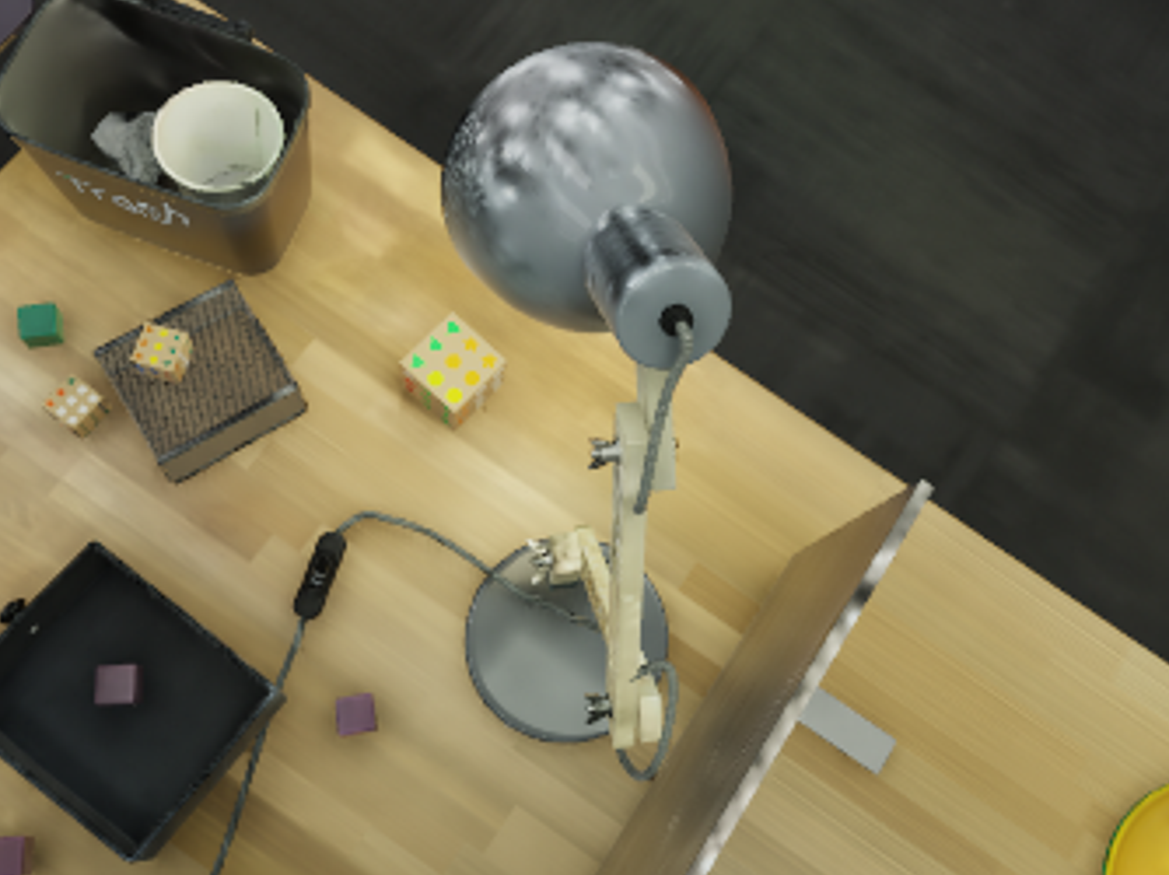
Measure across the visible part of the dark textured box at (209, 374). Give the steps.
Actual size ≈ 10.7 cm
Edge pixels: (133, 421), (269, 339)
Apparent size = √((269 - 133)² + (421 - 339)²) = 159 px
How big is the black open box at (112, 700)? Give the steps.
Actual size ≈ 18.8 cm
Edge pixels: (3, 609), (216, 787)
Apparent size = √((216 - 3)² + (787 - 609)²) = 278 px
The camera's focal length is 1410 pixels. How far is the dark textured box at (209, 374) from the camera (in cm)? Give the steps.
Depth = focal length × actual size / apparent size = 1410 × 10.7 / 159 = 94.9 cm
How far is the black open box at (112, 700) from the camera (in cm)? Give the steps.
Depth = focal length × actual size / apparent size = 1410 × 18.8 / 278 = 95.4 cm
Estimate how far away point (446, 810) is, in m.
0.991
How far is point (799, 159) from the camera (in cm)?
202.8
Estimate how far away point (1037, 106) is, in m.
2.129
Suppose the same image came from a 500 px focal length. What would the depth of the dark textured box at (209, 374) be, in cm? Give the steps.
Depth = focal length × actual size / apparent size = 500 × 10.7 / 159 = 33.6 cm
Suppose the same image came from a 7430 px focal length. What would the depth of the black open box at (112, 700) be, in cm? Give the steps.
Depth = focal length × actual size / apparent size = 7430 × 18.8 / 278 = 502.5 cm
